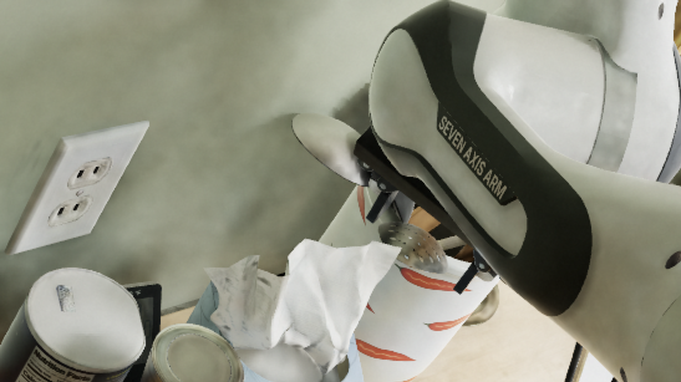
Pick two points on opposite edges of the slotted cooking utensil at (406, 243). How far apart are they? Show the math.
True span ≈ 6.0 cm
Opposite edges: (378, 229), (448, 264)
Span in the image = √((448 − 378)² + (264 − 229)²) = 78 px
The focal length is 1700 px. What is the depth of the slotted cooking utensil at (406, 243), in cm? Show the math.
Distance from the camera = focal length × true span ÷ span in the image = 1700 × 6.0 ÷ 78 = 130.8 cm
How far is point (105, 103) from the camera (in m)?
1.072
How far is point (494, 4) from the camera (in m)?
1.300
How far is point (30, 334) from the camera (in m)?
1.113
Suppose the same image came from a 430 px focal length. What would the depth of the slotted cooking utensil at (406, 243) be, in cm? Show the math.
Distance from the camera = focal length × true span ÷ span in the image = 430 × 6.0 ÷ 78 = 33.1 cm
